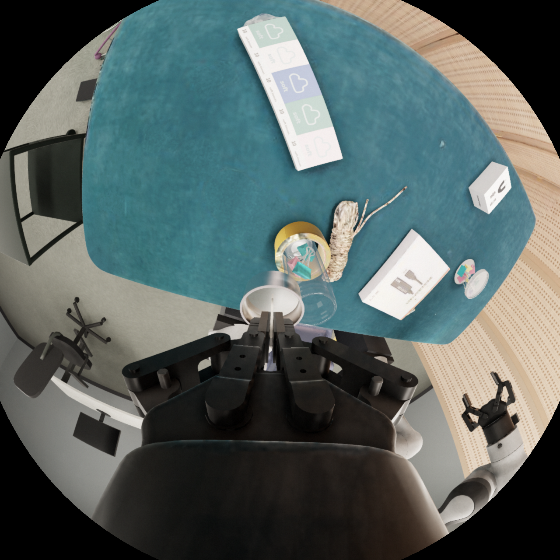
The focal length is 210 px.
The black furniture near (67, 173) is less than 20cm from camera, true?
Nope
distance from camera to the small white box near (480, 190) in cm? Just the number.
29.3
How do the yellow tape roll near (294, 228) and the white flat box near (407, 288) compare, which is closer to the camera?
yellow tape roll
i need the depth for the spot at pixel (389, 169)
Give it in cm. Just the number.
32.2
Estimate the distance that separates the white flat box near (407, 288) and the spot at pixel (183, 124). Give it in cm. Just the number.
59.3
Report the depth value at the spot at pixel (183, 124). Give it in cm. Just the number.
26.4
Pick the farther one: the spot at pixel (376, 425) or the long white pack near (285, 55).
long white pack near (285, 55)
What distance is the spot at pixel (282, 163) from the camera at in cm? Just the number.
32.0
